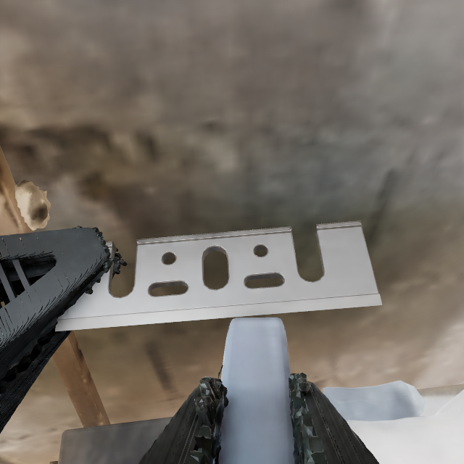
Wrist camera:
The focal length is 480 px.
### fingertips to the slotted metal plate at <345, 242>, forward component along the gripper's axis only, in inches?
2.5 inches

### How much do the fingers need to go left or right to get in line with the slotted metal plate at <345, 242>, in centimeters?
right: 2.8 centimeters

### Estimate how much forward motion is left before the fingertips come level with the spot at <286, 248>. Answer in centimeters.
6.1 centimeters

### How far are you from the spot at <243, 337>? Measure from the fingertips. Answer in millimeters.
23 millimeters

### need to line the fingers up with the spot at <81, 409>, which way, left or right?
left

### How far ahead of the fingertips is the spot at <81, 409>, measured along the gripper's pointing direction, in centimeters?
19.2 centimeters

